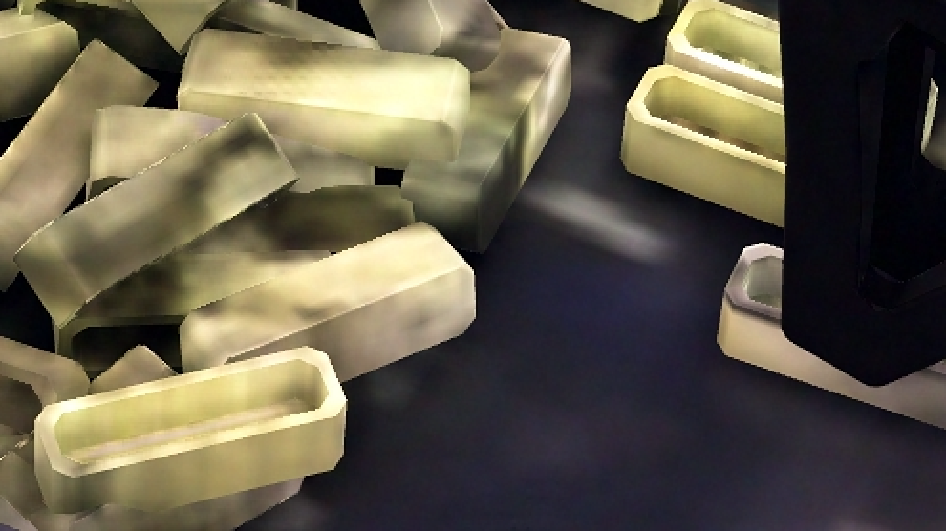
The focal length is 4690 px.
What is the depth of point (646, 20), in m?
0.621
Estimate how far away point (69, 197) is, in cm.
58.6
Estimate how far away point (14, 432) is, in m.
0.556
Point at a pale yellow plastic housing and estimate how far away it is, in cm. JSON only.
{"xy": [738, 149], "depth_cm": 60.3}
